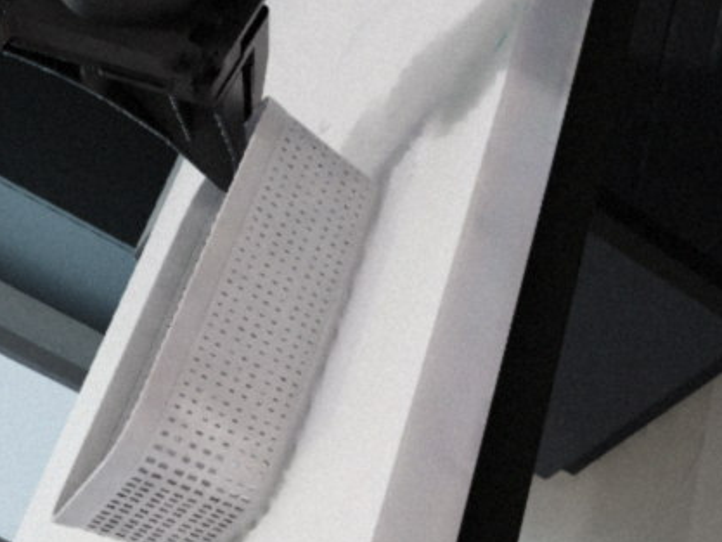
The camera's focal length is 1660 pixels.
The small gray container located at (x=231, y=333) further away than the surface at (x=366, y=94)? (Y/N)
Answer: N.
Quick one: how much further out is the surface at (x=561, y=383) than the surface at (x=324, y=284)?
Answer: About 1515 millimetres.
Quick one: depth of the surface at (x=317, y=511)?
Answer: About 545 millimetres.
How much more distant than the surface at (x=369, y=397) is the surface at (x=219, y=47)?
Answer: About 104 millimetres.
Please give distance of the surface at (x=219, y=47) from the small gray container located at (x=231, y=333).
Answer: About 118 millimetres.
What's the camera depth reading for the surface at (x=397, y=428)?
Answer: About 511 millimetres.
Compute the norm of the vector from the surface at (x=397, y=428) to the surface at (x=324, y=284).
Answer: About 153 millimetres.
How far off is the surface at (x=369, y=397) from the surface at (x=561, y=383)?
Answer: About 1636 millimetres.
